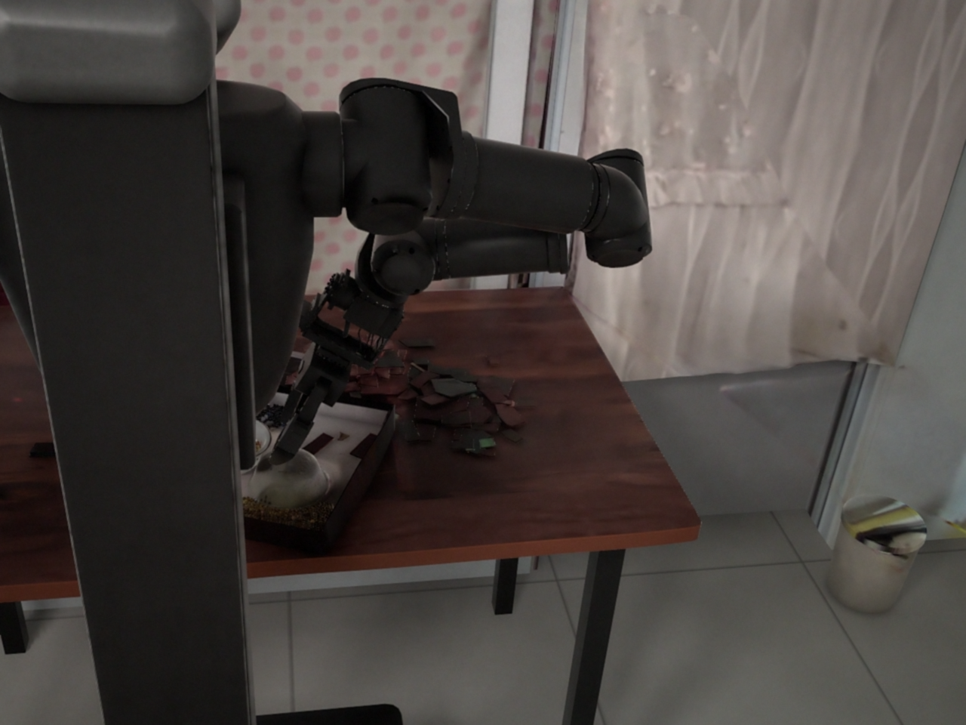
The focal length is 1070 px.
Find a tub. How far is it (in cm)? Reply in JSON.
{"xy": [878, 579], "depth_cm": 234.0}
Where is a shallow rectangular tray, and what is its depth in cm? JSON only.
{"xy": [345, 418], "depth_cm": 161.4}
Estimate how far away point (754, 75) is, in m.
1.89
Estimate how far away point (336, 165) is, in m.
1.01
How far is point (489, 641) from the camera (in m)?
2.25
